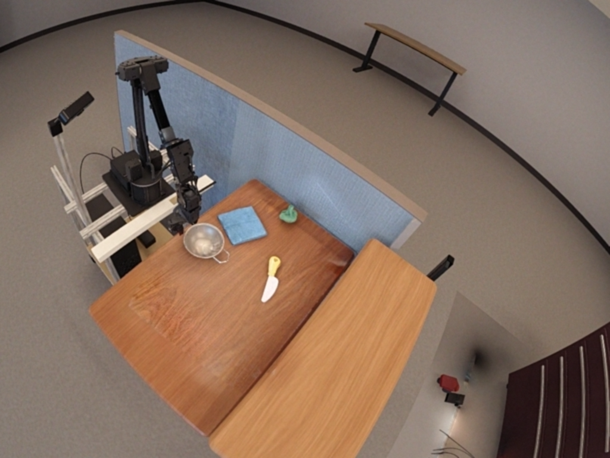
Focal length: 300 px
How far into the scene is the blue cloth at (x=244, y=220), counting from the camera?

Estimated at 790 millimetres.

I'm wondering how far the blue cloth at (x=244, y=220) is from the silver metal bowl at (x=211, y=244).

They're about 125 millimetres apart.

Along the viewing direction, how far away is the toy knife at (x=275, y=265)?

Approximately 725 millimetres.

which of the surface at (x=191, y=456) and the surface at (x=439, y=214) does the camera see from farther away

The surface at (x=439, y=214) is the farther one.

Measure the toy knife at (x=275, y=265) to the surface at (x=429, y=354), straight line.

I get 1103 millimetres.

From the viewpoint of this shot, is the silver metal bowl at (x=211, y=244) under 2000 millimetres away? Return a boolean.

True

Is the surface at (x=37, y=253) nearer the camera than the surface at (x=140, y=165), or is it the reverse?

The surface at (x=140, y=165) is closest.

Find the depth of the surface at (x=429, y=354).

It's about 1349 millimetres away.

